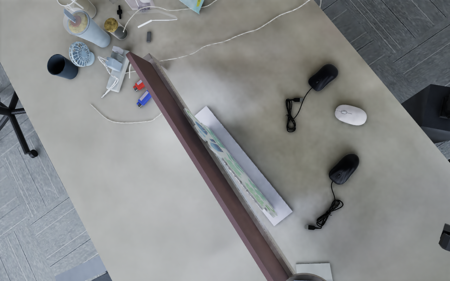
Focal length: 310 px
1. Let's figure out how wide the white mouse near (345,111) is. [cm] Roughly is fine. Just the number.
6
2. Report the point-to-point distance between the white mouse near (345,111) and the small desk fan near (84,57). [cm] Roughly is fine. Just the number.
101
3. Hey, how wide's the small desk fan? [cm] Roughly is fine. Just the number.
11
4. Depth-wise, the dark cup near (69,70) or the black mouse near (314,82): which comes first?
black mouse
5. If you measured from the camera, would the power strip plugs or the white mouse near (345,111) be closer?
white mouse
